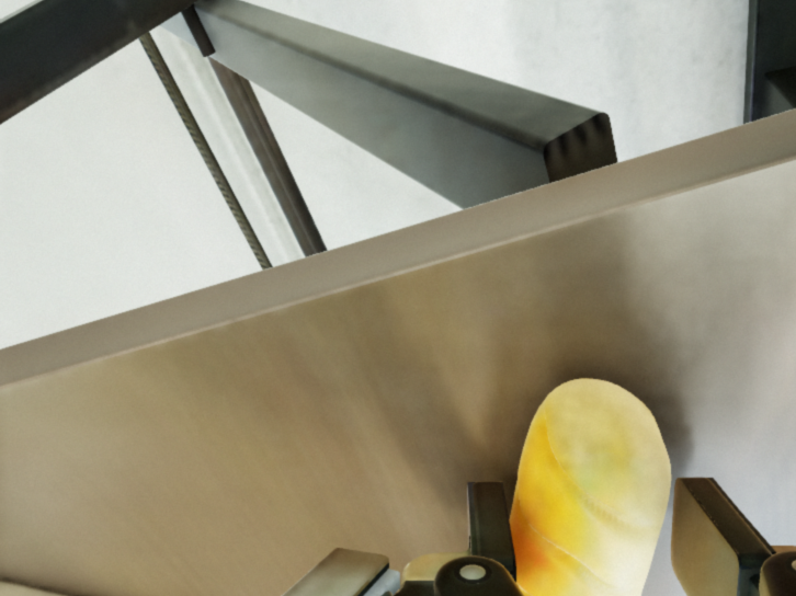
1. Hey, is the hand aimed at the spot at (65, 519) to within about 5 cm? Write 1 for yes and 0 for no.
0
2. What vertical correction in the tool frame aligns the tool tip with the spot at (262, 80) (centimetres)?
up 10.6
3. Forward gap along the approach axis between gripper tips and the spot at (55, 513) (centimetres)?
0.7
4. What lateral offset do the fingertips have to make up to be aligned with the spot at (262, 80) (centimetres)?
left 10.9
5. Which direction, left or right, aligns the end effector with the spot at (55, 513)?
left
6. Could you estimate how far the spot at (65, 519) is from the camera (centimetres)?
18.1
7. Can you tell how far the spot at (262, 80) is from the camera (centimetres)?
33.2
